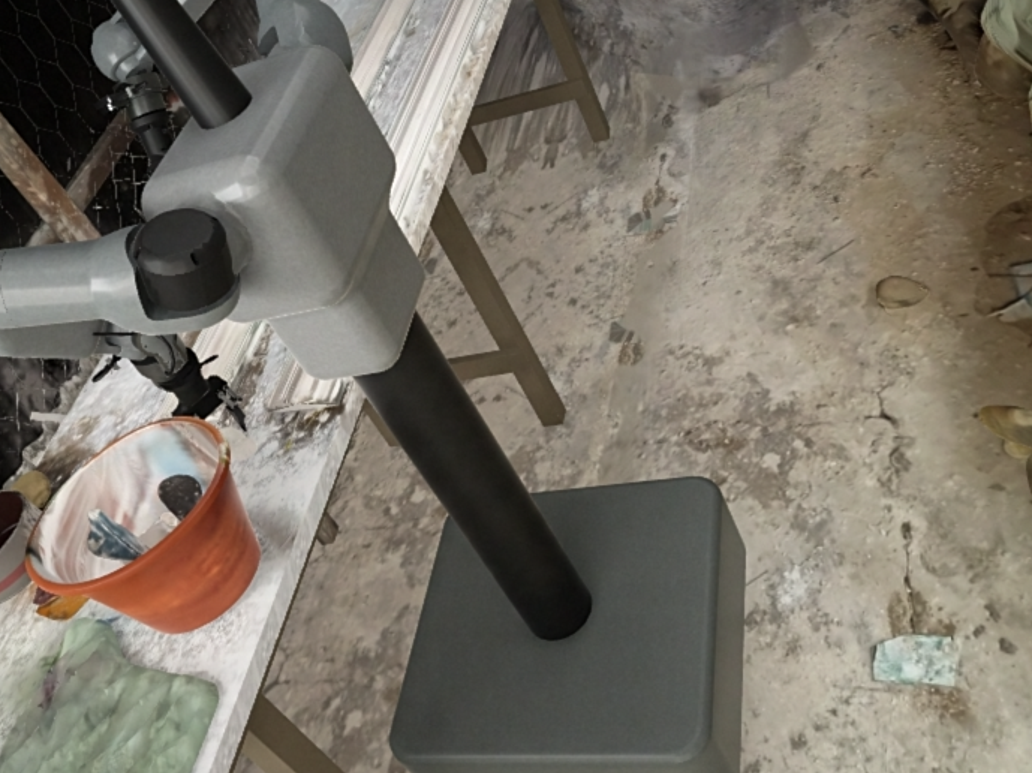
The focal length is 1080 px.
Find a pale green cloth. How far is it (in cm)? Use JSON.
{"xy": [71, 772], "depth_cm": 132.4}
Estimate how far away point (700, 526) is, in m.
1.975
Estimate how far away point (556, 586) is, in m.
1.846
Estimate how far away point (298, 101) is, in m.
1.283
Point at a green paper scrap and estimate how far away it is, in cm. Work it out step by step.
Pixel: (894, 656)
Opposite edges: (872, 661), (955, 661)
Apparent size = 955 - 872 = 83 px
True size ≈ 13.8 cm
Depth = focal length × true size / apparent size = 1080 × 13.8 / 83 = 179.6 cm
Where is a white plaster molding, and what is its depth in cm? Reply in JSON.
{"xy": [388, 26], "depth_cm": 263.0}
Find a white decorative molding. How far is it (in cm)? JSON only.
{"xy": [466, 6], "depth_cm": 252.5}
